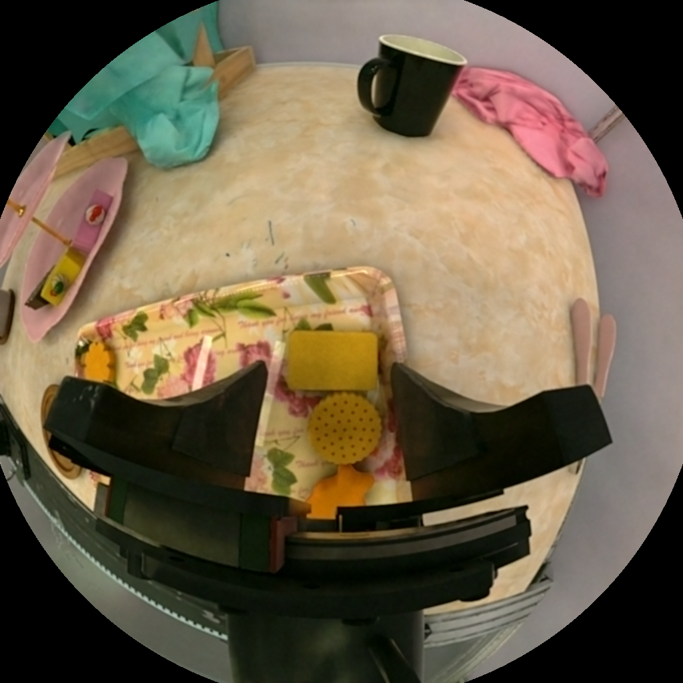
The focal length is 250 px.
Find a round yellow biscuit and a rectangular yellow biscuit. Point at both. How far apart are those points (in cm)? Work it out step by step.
Round yellow biscuit: pixel (344, 423), depth ≈ 14.9 cm
Rectangular yellow biscuit: pixel (338, 356), depth ≈ 15.6 cm
Difference across the image ≈ 4.1 cm
Depth difference = 15.6 - 14.9 = 0.7 cm
Straight-line distance = √(difference across the image² + depth difference²) = √(4.1² + 0.7²) = 4.2 cm
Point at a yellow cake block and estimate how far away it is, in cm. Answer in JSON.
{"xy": [71, 271], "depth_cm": 14.7}
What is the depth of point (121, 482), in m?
0.023
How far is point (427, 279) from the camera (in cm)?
18.0
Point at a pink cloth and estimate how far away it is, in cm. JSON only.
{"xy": [504, 111], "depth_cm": 20.0}
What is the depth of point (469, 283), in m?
0.182
